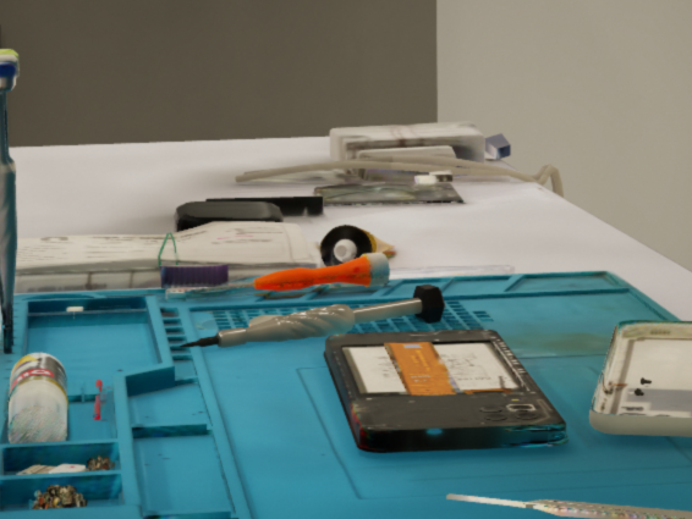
Find the distance between the beige cable at (x=542, y=180) and the camera. Measure in m. Round it. -> 1.44
I'd like the distance from the camera to the bottle at (x=40, y=395). Measure in m. Round it. -> 0.76
How far into the scene is the metal tweezers at (x=565, y=506), counting from the camera, in m? Round it. -> 0.64
Could you estimate how far the silver screwdriver at (x=341, y=323) is from the camera, in m? Round it. -> 0.95
Tell me the distance from the camera to point (x=659, y=335). Measure in m. Round it. -> 0.93
From the camera, how far is point (x=366, y=343), in m? Round it. -> 0.89
Give me the depth of point (x=462, y=321). Measure in m. Round it. -> 0.98
Check: point (x=466, y=357) nearer than 2 meters to camera? Yes or no? -> Yes
